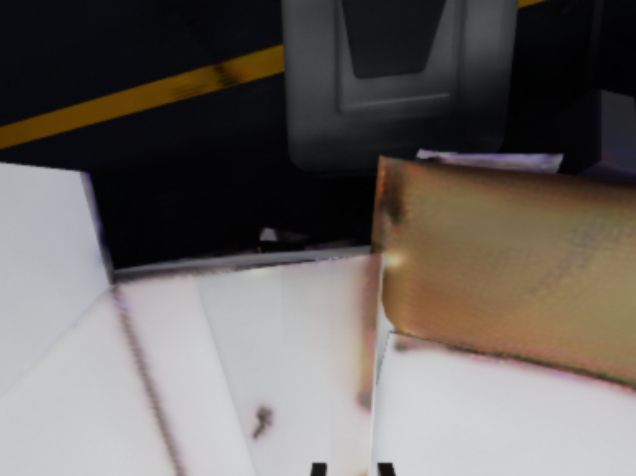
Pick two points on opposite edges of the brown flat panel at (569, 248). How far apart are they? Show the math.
Physical span ≈ 15.0 cm
Edges: (558, 370), (576, 176)
Span in pixels = sqrt((576 - 558)^2 + (370 - 176)^2) = 195 px
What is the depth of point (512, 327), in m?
0.20
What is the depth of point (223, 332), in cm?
26.2
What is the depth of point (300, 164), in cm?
68.5
